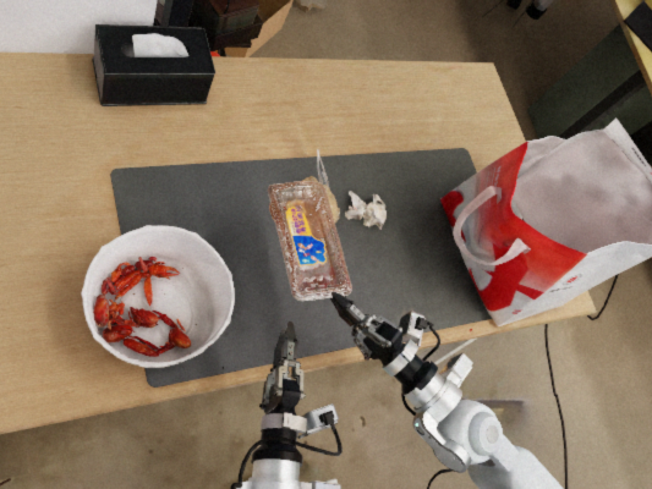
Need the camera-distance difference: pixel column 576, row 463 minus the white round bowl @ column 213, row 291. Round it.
103 centimeters
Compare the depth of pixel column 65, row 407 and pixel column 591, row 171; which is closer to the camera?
pixel column 65, row 407
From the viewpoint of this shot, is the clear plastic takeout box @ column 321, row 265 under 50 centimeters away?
no
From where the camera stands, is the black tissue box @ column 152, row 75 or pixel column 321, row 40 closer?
the black tissue box @ column 152, row 75
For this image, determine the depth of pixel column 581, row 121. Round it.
217 centimeters
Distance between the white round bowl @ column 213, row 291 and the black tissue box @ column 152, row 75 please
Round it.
41 centimeters
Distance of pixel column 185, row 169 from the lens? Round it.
119 centimeters
